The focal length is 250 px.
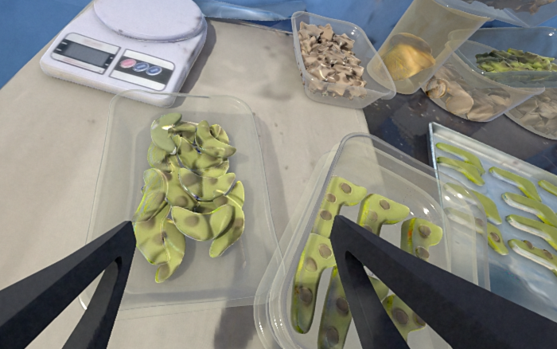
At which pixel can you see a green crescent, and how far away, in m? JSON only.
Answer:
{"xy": [192, 186], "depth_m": 0.200}

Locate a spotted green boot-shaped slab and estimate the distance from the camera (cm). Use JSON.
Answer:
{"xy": [375, 218], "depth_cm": 22.8}

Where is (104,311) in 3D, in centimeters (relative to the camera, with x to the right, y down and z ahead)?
(-6.4, 4.9, 8.1)

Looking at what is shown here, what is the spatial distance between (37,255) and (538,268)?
50.4 centimetres

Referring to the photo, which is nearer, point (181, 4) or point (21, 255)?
point (21, 255)

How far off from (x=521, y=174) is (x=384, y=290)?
39.0 cm

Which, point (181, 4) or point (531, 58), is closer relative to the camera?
point (181, 4)

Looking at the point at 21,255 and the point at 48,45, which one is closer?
the point at 21,255

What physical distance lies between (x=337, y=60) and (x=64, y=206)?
385 millimetres

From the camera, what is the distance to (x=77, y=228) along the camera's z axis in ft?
0.562

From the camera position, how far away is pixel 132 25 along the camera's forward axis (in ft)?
0.886

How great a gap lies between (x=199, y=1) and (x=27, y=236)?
413 millimetres

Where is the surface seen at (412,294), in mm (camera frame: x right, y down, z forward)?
(32, 30, 74)

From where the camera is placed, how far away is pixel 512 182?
0.431 meters

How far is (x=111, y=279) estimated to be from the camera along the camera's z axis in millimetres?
87

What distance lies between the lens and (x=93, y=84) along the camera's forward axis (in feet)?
0.762

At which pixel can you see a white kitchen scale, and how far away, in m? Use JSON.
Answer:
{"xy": [121, 52], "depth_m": 0.254}

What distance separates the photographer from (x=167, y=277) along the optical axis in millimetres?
172

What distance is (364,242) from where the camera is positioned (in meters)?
0.093

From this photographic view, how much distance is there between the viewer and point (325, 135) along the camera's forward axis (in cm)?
33.5
